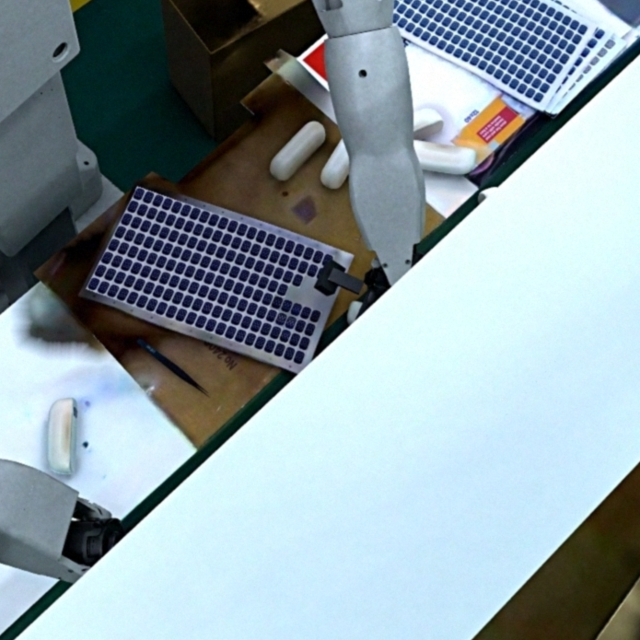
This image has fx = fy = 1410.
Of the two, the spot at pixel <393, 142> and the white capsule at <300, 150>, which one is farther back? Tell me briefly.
Looks like the white capsule at <300, 150>.
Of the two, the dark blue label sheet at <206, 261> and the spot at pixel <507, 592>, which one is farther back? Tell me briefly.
Looks like the dark blue label sheet at <206, 261>.
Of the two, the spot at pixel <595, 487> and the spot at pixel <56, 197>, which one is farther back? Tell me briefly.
Looks like the spot at pixel <56, 197>.
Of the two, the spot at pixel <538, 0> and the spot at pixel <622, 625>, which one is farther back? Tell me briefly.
Looks like the spot at pixel <538, 0>.
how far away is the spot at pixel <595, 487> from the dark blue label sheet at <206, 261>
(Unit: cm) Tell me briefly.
About 89 cm apart.
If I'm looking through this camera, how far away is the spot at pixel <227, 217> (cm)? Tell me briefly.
It's roughly 213 cm from the lens.
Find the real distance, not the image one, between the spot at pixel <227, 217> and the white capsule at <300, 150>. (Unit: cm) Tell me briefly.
Approximately 15 cm.
